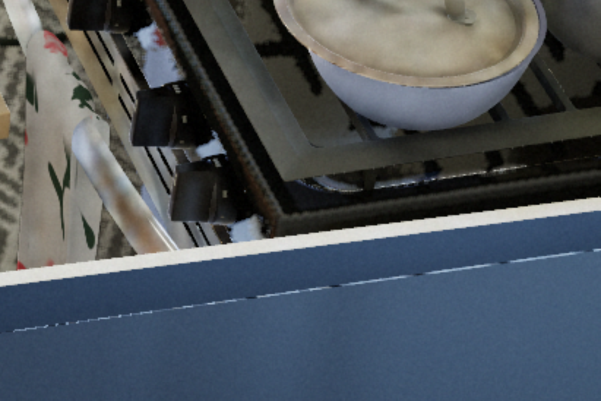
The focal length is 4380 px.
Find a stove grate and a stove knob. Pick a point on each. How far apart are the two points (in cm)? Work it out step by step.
Stove grate: at (282, 142), depth ≈ 311.7 cm
Stove knob: at (192, 199), depth ≈ 323.0 cm
Offset in the image plane ≈ 7.6 cm
Depth offset = 323.0 - 311.7 = 11.3 cm
Distance = √(offset in the image plane² + depth offset²) = √(7.6² + 11.3²) = 13.6 cm
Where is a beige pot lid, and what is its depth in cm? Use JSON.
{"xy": [452, 38], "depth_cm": 311.1}
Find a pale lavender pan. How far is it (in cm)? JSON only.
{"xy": [442, 104], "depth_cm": 309.2}
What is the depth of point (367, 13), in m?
3.12
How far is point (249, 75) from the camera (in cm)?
317.9
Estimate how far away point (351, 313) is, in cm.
306.8
